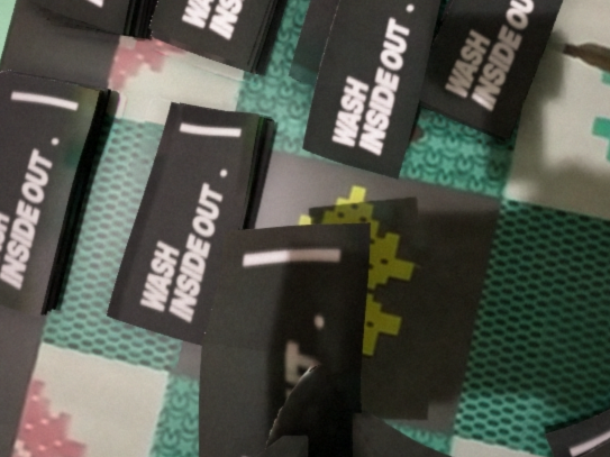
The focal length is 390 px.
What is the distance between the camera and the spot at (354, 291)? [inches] 3.4
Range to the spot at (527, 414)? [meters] 0.160
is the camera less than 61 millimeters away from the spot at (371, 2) No
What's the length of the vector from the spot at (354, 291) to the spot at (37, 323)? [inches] 5.8
